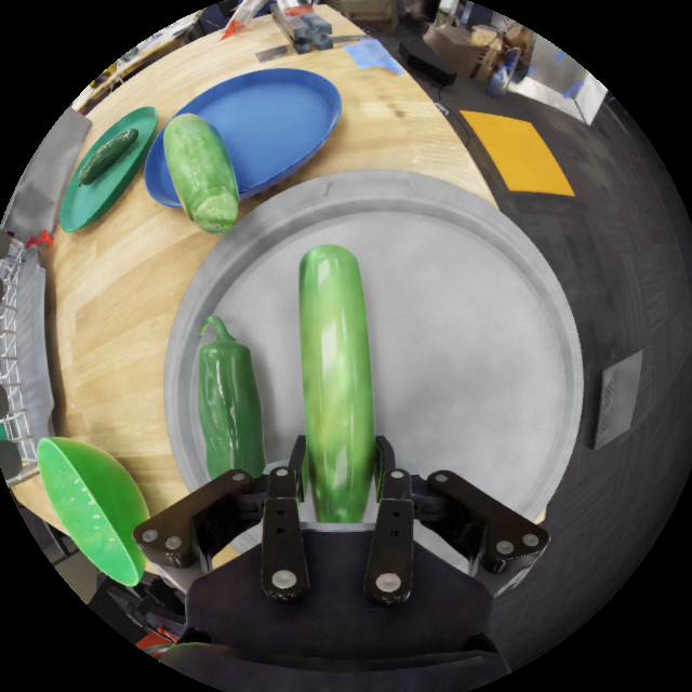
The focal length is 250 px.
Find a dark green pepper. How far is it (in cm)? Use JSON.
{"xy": [236, 391], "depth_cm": 12.3}
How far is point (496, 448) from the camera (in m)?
0.152
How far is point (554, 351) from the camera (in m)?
0.151
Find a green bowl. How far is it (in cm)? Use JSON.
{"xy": [100, 473], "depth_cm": 11.1}
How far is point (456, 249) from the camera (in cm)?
15.2
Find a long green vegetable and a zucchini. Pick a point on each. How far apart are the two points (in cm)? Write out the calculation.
Long green vegetable: at (211, 172), depth ≈ 9.9 cm
Zucchini: at (350, 401), depth ≈ 11.7 cm
Difference across the image ≈ 14.0 cm
Depth difference = 11.7 - 9.9 = 1.8 cm
Straight-line distance = √(difference across the image² + depth difference²) = √(14.0² + 1.8²) = 14.1 cm
